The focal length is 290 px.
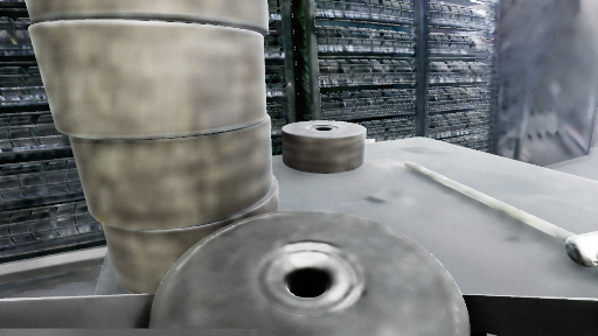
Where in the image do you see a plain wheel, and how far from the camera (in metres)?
[108,77], 0.101 metres

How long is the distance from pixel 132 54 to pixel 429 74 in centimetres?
163.0

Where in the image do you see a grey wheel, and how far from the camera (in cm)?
[300,146], 30.8 cm

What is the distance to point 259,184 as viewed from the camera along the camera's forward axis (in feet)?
0.488

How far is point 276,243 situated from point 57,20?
11.0 cm

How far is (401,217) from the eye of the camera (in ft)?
0.721

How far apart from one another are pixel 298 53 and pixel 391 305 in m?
1.389

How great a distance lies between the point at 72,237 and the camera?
966 mm

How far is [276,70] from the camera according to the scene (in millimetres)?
1169

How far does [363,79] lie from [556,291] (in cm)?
129.1

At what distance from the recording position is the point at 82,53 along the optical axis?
0.325 feet

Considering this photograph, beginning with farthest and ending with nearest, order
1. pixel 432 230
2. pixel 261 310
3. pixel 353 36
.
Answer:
pixel 353 36
pixel 432 230
pixel 261 310

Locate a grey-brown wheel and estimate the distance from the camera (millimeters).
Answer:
(136, 187), 118 millimeters

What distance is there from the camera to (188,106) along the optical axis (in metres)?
0.111

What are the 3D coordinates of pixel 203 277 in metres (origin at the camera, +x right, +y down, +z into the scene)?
(-0.032, 0.037, 0.098)

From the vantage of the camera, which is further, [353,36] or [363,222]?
[353,36]

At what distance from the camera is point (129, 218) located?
12.4 cm

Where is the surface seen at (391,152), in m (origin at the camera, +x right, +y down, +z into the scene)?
(0.123, -0.021, 0.388)

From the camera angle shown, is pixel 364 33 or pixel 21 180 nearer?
pixel 21 180

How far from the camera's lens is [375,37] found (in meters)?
1.341
